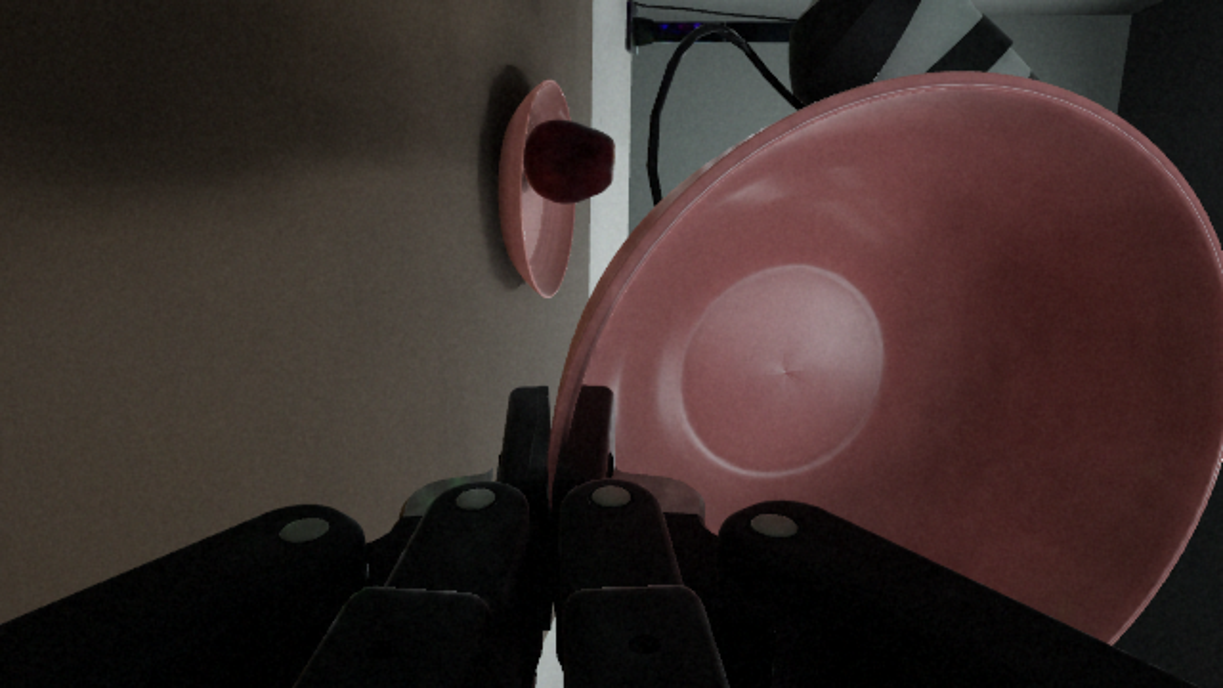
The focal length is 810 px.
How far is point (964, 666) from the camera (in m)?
0.067
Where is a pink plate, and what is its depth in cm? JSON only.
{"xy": [530, 230], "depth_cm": 77.8}
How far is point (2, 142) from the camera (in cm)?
24.5
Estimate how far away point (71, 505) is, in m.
0.277
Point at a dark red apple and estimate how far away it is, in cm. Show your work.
Pixel: (579, 150)
Edge pixels: (569, 120), (569, 204)
Size in pixels = 204 - 120 = 84 px
Real size ≈ 7.4 cm
Depth = focal length × real size / size in pixels = 810 × 7.4 / 84 = 71.4 cm
